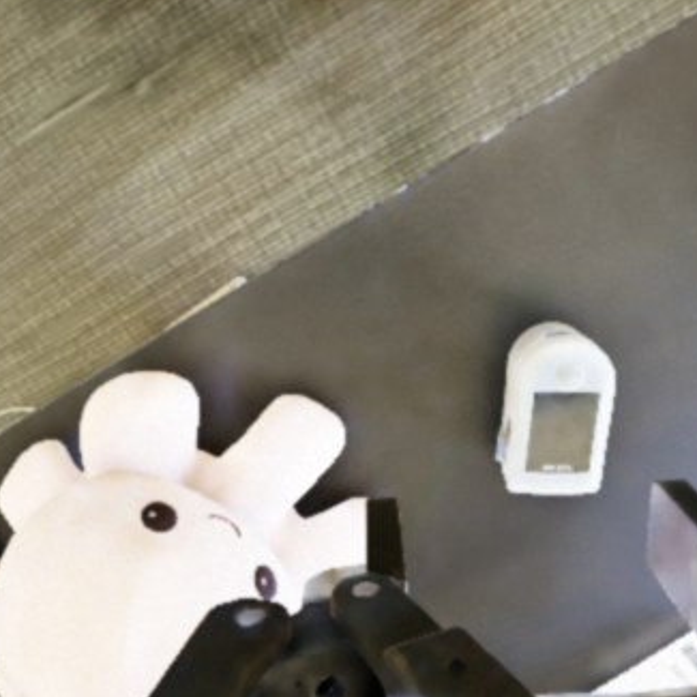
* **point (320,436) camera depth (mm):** 291
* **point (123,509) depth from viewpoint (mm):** 242
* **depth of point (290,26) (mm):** 956
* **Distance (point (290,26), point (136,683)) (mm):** 880
